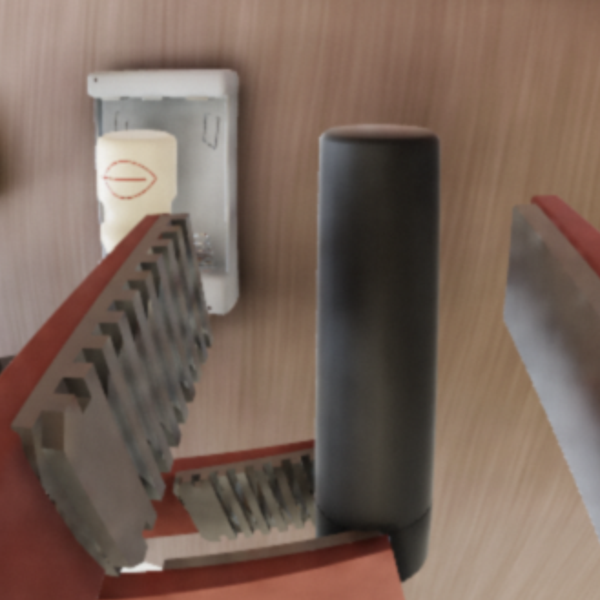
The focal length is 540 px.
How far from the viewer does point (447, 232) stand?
15.9cm

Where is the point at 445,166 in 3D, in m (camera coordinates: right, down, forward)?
(0.043, -0.039, 0.151)

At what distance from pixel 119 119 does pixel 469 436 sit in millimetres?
163

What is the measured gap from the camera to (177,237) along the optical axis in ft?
0.211

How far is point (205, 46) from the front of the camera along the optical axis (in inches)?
5.98

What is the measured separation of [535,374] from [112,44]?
163 millimetres

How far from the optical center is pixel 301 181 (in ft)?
0.533

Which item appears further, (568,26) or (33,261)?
(33,261)

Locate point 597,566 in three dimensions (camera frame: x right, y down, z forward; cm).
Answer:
(13.3, 13.0, 20.4)

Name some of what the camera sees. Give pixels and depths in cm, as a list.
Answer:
- black cylinder [367,475]: 8.3 cm

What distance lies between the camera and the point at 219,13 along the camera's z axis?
0.147m

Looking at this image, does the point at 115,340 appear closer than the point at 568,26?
Yes

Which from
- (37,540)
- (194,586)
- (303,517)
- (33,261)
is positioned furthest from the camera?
(33,261)

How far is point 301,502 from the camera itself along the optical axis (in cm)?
11.5

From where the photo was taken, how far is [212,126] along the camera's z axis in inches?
6.06

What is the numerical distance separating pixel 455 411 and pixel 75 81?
0.580ft

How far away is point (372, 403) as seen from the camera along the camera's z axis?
0.078m

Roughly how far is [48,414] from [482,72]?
0.469 ft
